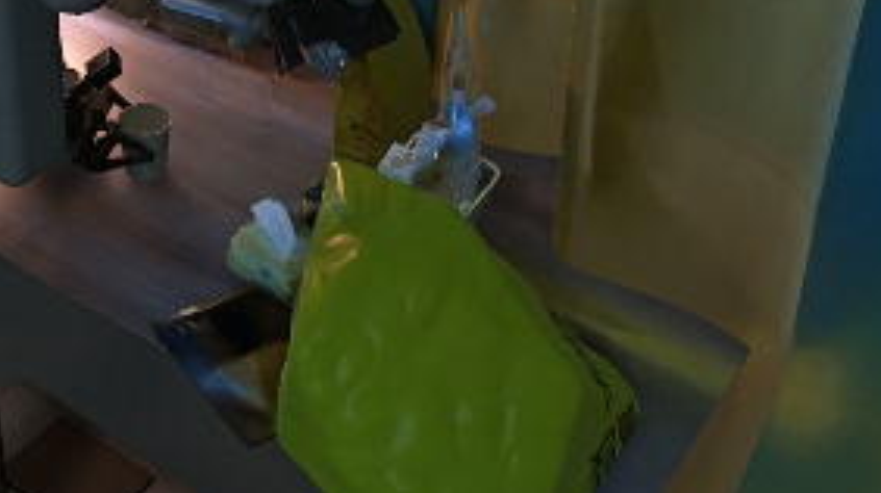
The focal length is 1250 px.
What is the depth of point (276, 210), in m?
1.50
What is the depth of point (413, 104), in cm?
163.7
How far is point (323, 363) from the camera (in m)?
1.21
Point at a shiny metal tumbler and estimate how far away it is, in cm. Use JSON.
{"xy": [214, 17], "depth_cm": 186.7}
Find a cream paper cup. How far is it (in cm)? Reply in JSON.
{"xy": [157, 120], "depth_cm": 164.3}
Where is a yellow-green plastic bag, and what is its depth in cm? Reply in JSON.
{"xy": [385, 351], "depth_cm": 121.3}
